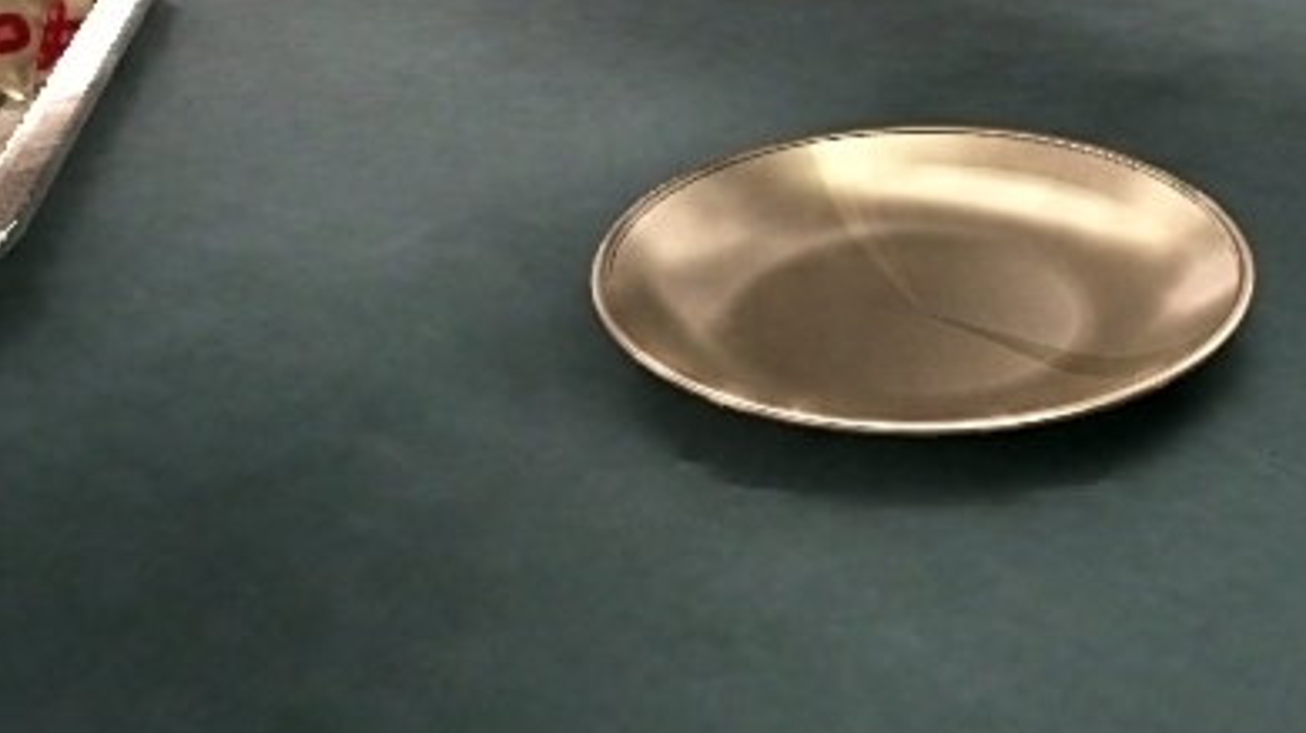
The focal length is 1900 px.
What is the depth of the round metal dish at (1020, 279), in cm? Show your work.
True size ≈ 13.4 cm
Edge pixels: (593, 279), (1255, 279)
Size in the image = 1255 − 593 = 662 px
Distance from the camera = focal length × true size ÷ size in the image = 1900 × 13.4 ÷ 662 = 38.5 cm
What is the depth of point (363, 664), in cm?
30.6
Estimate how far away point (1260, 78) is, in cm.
51.2
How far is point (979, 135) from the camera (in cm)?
44.6
